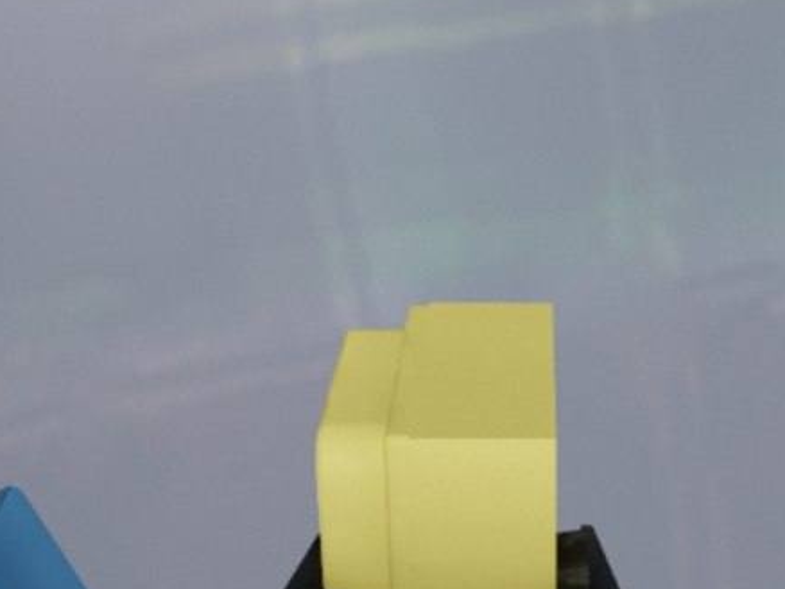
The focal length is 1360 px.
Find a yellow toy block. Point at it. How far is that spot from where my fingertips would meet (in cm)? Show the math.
Where the fingertips would meet: at (460, 534), depth ~ 12.8 cm
Yellow toy block: at (465, 389), depth ~ 11.0 cm
Forward = object depth - fingertip depth = 11.0 - 12.8 = -1.8 cm
Right of the fingertips ~ 0.1 cm
Down from the fingertips ~ -1.7 cm
Total distance = sqrt(forward**2 + right**2 + down**2) = sqrt((-1.8)**2 + 0.1**2 + (-1.7)**2) = 2.5 cm
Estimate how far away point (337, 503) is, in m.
0.106
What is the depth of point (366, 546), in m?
0.107
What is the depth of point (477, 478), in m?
0.104
